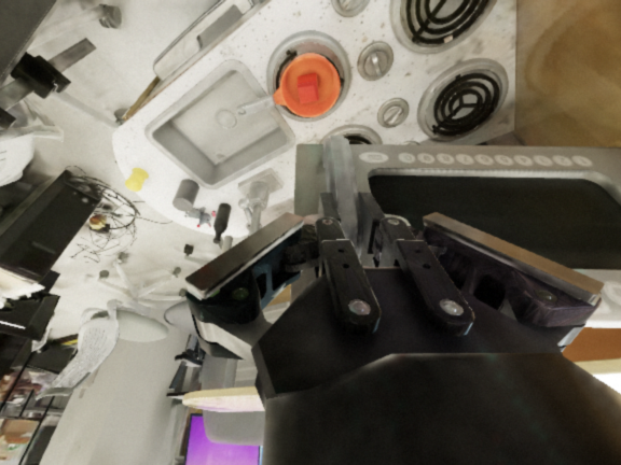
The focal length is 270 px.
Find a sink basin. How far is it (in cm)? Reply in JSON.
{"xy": [202, 127], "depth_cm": 58.2}
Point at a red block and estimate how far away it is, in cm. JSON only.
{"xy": [304, 87], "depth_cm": 39.8}
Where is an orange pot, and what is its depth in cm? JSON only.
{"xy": [326, 78], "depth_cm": 41.4}
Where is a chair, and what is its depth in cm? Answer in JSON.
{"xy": [114, 318], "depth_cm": 168.6}
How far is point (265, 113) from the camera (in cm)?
55.3
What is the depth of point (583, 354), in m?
0.28
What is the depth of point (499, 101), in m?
0.44
